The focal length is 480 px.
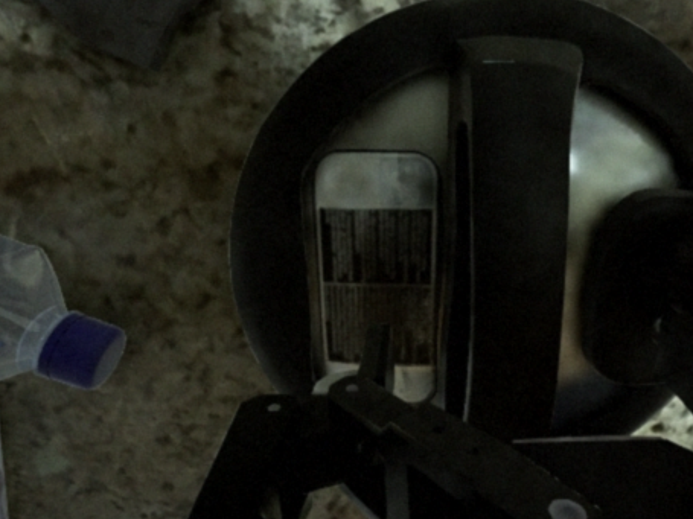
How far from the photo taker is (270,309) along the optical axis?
0.205 m

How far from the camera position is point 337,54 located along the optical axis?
18.2 cm

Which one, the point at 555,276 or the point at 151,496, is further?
the point at 151,496

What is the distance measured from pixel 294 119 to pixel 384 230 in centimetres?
5.2

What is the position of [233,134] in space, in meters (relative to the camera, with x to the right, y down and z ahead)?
(-0.050, -0.058, 0.236)

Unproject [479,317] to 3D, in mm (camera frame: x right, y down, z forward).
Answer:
(39, 17, 137)

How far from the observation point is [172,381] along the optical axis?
0.281 meters

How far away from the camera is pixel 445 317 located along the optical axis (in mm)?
189

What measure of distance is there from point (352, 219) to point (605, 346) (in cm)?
11.1

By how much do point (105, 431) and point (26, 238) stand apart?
0.115 meters

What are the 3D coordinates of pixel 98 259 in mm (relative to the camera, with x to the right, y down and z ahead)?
(-122, 1, 263)

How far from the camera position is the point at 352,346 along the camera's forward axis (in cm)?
20.5

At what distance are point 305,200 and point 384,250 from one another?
1.43 inches

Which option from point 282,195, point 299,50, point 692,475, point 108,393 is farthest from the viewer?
point 108,393

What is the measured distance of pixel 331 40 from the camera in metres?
0.219

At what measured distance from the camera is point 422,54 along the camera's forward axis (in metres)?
0.170

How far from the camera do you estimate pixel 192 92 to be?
0.233 meters

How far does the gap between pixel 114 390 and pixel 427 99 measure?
23.2cm

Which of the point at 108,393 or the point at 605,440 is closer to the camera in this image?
the point at 605,440

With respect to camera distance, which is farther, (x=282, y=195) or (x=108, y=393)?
(x=108, y=393)

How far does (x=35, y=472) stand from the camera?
31.0 cm

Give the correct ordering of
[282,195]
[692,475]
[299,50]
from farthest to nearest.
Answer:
[299,50], [282,195], [692,475]

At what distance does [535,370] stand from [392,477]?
0.218 ft
